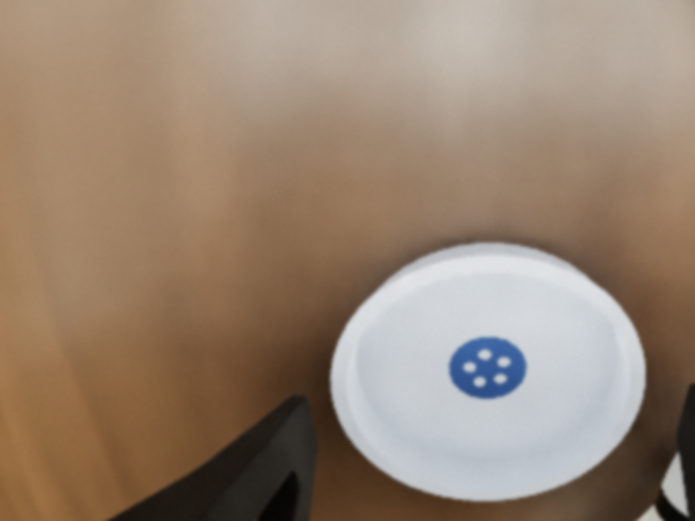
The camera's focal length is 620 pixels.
### How far away does the point at (484, 279) sit from the point where this was shot, in cm?
About 10.9 centimeters.

### At what distance from the camera does the white tube cap @ (545, 403) appear, in cm?
About 11.9 centimeters.

### If you stretched a string from the point at (484, 279) straight to the white tube cap @ (545, 403), how long would it be, in cm?
About 3.3 centimeters.

### Compute the depth of the point at (666, 285) in camera coordinates. In cm, please.
About 10.4 centimeters.

### How much distance separates the camera from the point at (281, 170), in cm?
About 10.7 centimeters.

### Where along the depth axis is the point at (182, 237), counting from the camera, in cm?
About 11.7 centimeters.

### Give me the range from the camera to the point at (670, 295). In cm, please.
About 10.5 centimeters.

### how far away is the point at (648, 344) from the camera in this shot
In cm, please.
About 11.1 centimeters.

